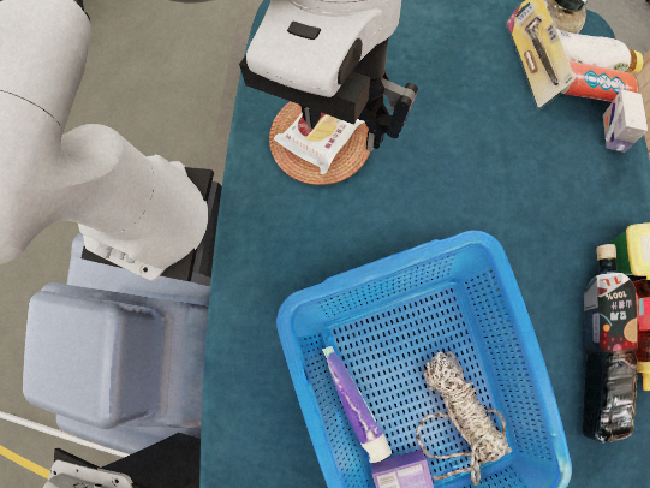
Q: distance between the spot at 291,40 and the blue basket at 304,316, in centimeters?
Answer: approx 32.0 cm
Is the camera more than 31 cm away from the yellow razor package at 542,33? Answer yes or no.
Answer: Yes
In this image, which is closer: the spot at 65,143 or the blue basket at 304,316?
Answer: The spot at 65,143 is the nearer one.
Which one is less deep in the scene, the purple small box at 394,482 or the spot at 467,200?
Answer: The purple small box at 394,482, it seems.
